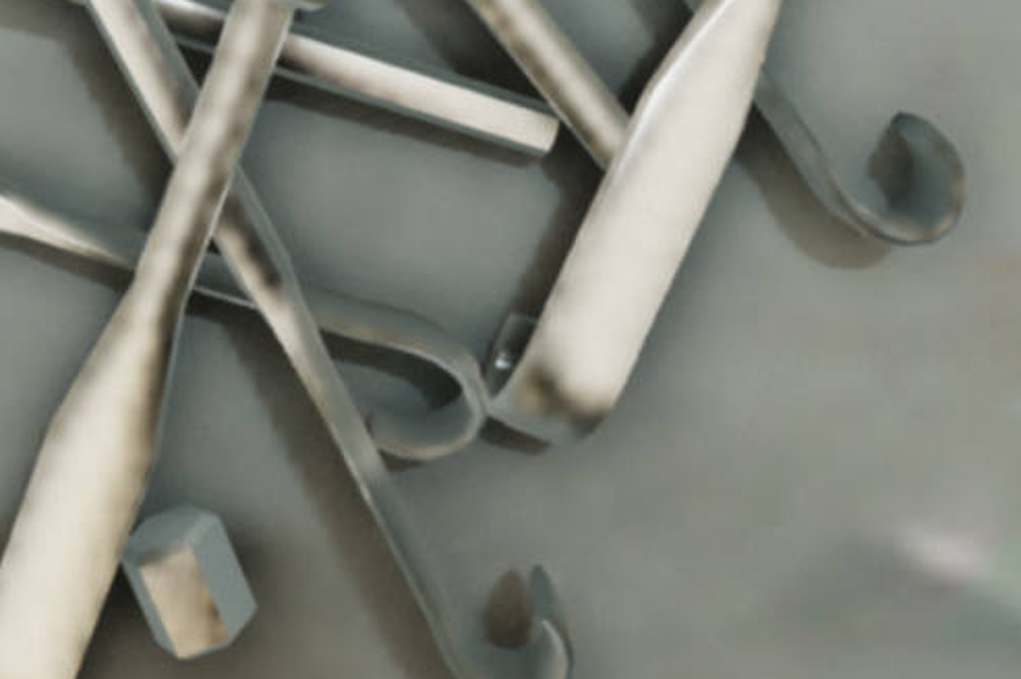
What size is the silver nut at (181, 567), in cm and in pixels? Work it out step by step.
Physical span ≈ 1.5 cm
Endpoints: (158, 513), (217, 649)
Apparent span = √((217 − 158)² + (649 − 513)²) = 148 px
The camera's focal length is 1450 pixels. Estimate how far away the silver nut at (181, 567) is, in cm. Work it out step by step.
Distance from the camera = focal length × physical span / apparent span = 1450 × 1.5 / 148 = 14.7 cm
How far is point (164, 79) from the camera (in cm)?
12.9
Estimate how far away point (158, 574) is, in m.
0.15
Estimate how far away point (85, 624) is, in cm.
14.2
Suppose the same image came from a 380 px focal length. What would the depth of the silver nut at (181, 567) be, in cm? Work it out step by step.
Distance from the camera = focal length × physical span / apparent span = 380 × 1.5 / 148 = 3.9 cm
